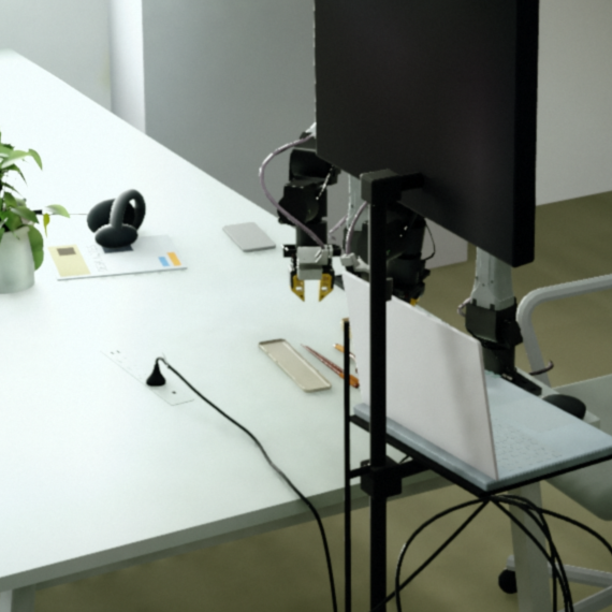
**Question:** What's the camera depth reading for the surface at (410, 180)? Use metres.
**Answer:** The estimated depth of the surface at (410, 180) from the camera is 3.70 meters.

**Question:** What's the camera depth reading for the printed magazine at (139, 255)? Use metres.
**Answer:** The estimated depth of the printed magazine at (139, 255) from the camera is 4.99 meters.

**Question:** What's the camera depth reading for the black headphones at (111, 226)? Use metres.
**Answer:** The estimated depth of the black headphones at (111, 226) from the camera is 5.02 meters.

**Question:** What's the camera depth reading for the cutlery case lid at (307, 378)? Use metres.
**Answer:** The estimated depth of the cutlery case lid at (307, 378) from the camera is 4.42 meters.

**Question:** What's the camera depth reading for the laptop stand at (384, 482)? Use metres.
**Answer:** The estimated depth of the laptop stand at (384, 482) from the camera is 3.84 meters.

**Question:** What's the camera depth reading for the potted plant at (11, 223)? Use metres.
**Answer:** The estimated depth of the potted plant at (11, 223) from the camera is 4.77 meters.

